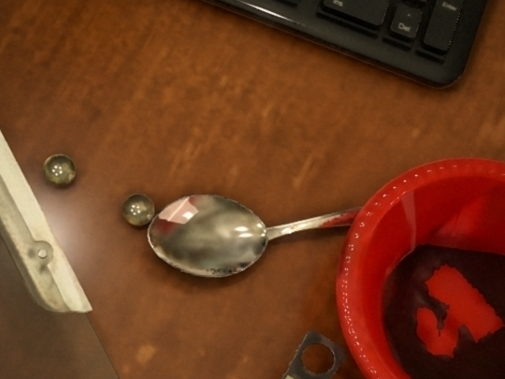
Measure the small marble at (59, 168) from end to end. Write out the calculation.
Real size ≈ 1.6 cm
Endpoints: (59, 154), (59, 186)
Apparent size = 186 - 154 = 32 px
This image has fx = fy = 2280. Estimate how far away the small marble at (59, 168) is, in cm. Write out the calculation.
Distance from the camera = focal length · real size / apparent size = 2280 · 1.6 / 32 = 114.0 cm
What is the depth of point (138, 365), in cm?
115.1
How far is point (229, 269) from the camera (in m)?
1.166
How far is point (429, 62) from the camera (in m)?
1.215
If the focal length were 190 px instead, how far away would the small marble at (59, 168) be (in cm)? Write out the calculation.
Distance from the camera = focal length · real size / apparent size = 190 · 1.6 / 32 = 9.5 cm
